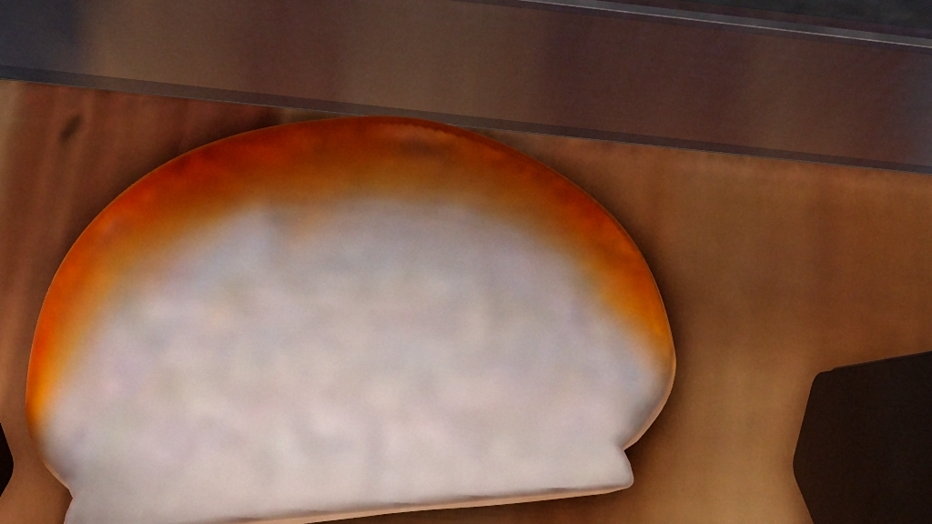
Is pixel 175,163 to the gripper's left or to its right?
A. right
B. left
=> B
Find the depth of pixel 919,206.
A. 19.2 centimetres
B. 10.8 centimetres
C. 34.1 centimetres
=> B
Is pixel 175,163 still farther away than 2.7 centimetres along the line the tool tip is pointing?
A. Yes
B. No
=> B
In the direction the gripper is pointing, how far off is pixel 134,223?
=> 0.9 centimetres
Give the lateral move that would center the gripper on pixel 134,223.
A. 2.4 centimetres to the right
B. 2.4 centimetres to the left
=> B
